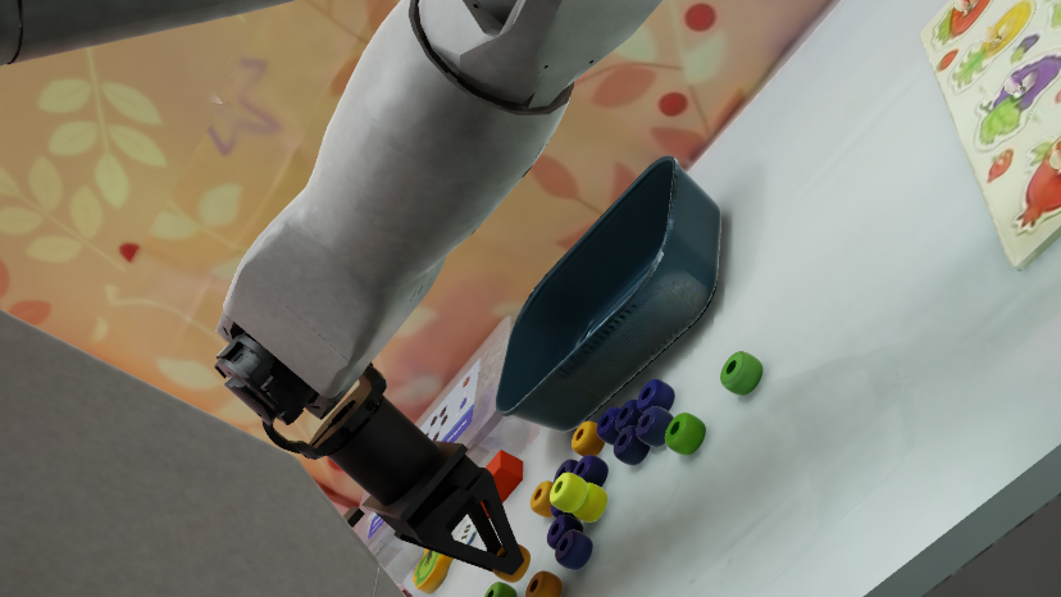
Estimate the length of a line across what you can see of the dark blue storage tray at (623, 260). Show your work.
Real size ≈ 23.9 cm
Opposite edges: (508, 416), (713, 200)
Apparent size = √((713 - 508)² + (416 - 200)²) = 298 px
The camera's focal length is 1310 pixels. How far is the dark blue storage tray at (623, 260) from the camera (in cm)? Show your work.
Distance from the camera = focal length · real size / apparent size = 1310 · 23.9 / 298 = 105.1 cm
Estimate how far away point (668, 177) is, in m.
1.072
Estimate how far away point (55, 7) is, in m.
0.393
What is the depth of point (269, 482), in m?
0.583
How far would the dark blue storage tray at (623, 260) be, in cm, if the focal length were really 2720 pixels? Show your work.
Distance from the camera = focal length · real size / apparent size = 2720 · 23.9 / 298 = 218.1 cm
